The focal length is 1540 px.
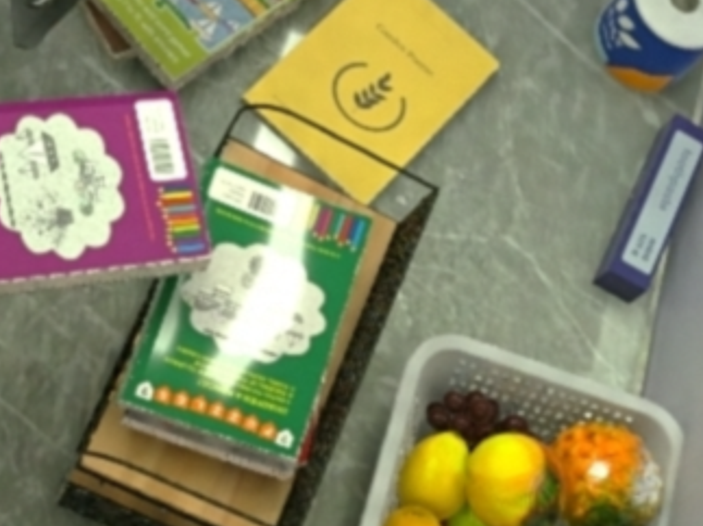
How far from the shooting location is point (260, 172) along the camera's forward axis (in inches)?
48.64

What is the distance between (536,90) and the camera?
59.77 inches

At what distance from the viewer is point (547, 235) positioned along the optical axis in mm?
1471

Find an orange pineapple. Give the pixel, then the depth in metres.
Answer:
[595, 487], 1.262 metres

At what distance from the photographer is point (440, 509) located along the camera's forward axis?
127.6cm

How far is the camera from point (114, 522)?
127.5 centimetres

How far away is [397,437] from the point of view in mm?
1259

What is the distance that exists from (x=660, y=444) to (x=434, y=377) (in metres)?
0.209

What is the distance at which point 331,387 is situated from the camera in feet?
3.948

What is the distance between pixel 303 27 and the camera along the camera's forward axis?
147.7cm

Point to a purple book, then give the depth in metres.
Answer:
(48, 209), 1.057 metres

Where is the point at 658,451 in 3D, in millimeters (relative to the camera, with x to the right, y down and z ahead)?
(270, 166, 1330)

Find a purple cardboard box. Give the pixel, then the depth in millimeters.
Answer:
(677, 172), 1478 millimeters

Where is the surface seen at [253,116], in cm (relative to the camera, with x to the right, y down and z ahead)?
(-8.9, -13.5, 143.5)

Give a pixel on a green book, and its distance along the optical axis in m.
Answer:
[253,316], 1.134 m
